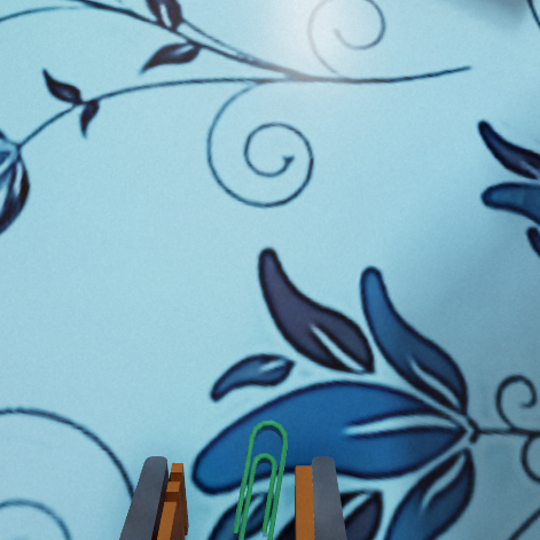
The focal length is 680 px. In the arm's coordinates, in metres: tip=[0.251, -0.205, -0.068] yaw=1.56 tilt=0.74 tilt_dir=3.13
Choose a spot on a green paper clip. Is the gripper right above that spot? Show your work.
Green paper clip: pixel (274, 516)
Spot straight below the gripper: (245, 481)
Gap right in the picture ≈ 0.006 m
Gap up in the picture ≈ -0.007 m
Picture right, in the arm's axes = (cos(yaw), sin(yaw)) = (cos(1.56), sin(1.56)) = (0.011, 1.000)
Picture up, in the arm's axes = (-sin(yaw), cos(yaw)) = (-1.000, 0.011)
Move = gap right × picture right + gap up × picture up = 0.006 × (0.011, 1.000) + (-0.007) × (-1.000, 0.011) = (0.007, 0.006) m
Target = tip + move = (0.251, -0.205) + (0.007, 0.006) = (0.258, -0.199) m
Length of the move = √(0.007² + 0.006²) = 0.009 m
Lined up (within 0.02 m)? 0.009 < 0.02, so yes
